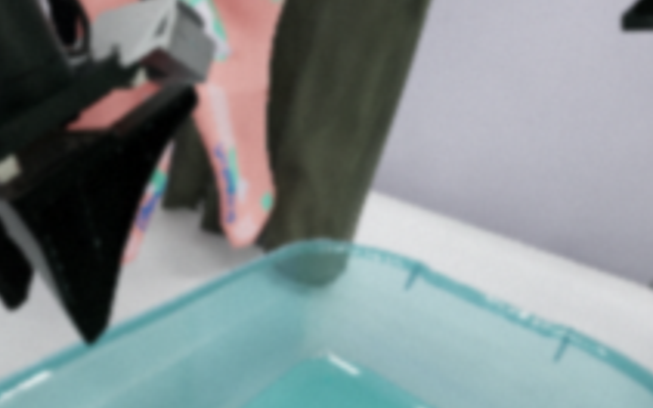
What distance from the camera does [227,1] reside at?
0.347 m

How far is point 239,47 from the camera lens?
0.371 metres

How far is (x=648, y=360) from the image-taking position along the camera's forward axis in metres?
0.541

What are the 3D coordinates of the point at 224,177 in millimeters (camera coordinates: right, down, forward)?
(-91, -22, 390)

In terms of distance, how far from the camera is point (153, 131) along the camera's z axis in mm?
207

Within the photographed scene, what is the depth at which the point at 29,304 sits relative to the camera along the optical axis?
0.340 meters

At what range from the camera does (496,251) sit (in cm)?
71.1

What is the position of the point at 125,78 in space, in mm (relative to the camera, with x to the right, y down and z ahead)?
(-92, -56, 200)

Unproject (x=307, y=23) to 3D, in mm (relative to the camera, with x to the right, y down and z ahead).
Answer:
(-30, -176, 488)

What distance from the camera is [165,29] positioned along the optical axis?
0.726 ft

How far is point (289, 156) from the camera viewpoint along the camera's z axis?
479 millimetres

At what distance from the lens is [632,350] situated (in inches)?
21.66
